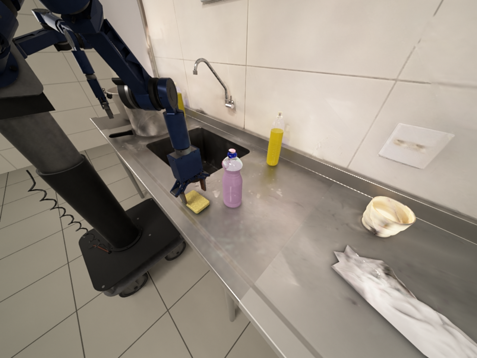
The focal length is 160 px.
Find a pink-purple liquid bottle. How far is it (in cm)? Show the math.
Position in the image: (230, 185)
Edges: (222, 182), (242, 182)
Span in pixels = 242 - 222 = 20 px
True span ~ 6.7 cm
Depth = focal length * true span / span in pixels = 160 * 6.7 / 20 = 53.6 cm
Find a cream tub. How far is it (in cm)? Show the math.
Position in the image: (391, 211)
Edges: (379, 236), (397, 201)
Span in pixels = sqrt((397 - 379)**2 + (236 - 201)**2) = 39 px
True span ~ 12.4 cm
Depth = focal length * true span / span in pixels = 160 * 12.4 / 39 = 50.9 cm
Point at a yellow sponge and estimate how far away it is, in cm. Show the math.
Position in the image: (195, 204)
Edges: (189, 209), (201, 195)
Span in pixels = sqrt((201 - 189)**2 + (209 - 195)**2) = 18 px
True span ~ 6.5 cm
Depth = focal length * true span / span in pixels = 160 * 6.5 / 18 = 57.8 cm
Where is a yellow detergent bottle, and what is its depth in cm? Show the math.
Position in the image: (271, 159)
Edges: (271, 165), (279, 119)
Span in pixels = sqrt((279 - 271)**2 + (165 - 119)**2) = 47 px
True span ~ 21.6 cm
Depth = focal length * true span / span in pixels = 160 * 21.6 / 47 = 73.5 cm
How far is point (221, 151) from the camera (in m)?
1.091
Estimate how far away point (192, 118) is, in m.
1.282
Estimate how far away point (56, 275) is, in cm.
119.9
